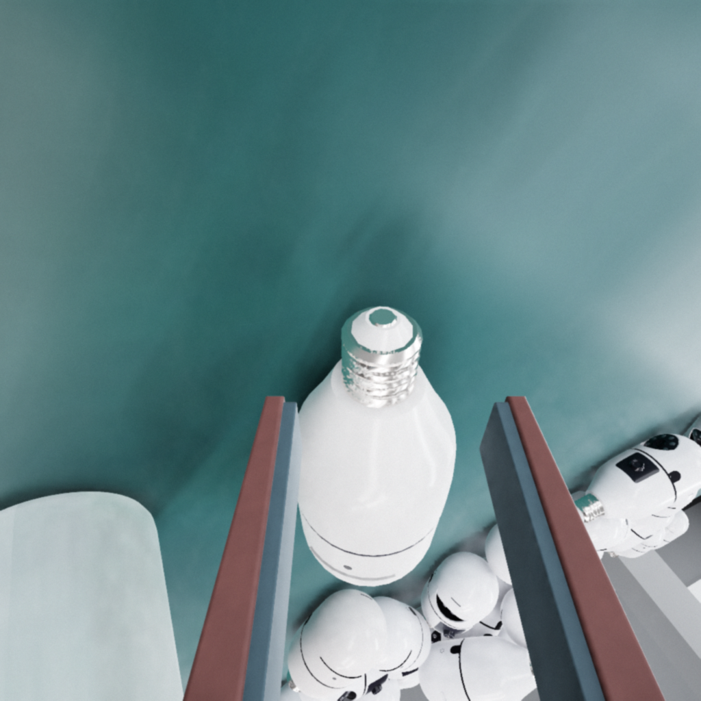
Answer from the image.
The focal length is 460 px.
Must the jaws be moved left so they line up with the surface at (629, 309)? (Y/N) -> N
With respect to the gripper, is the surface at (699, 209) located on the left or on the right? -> right
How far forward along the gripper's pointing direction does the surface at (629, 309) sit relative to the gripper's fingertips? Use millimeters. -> approximately 139mm
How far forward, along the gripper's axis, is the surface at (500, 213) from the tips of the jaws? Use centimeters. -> approximately 8.5cm
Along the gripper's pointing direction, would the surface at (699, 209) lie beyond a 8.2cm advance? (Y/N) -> Y
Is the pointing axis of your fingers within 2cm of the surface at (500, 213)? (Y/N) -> N
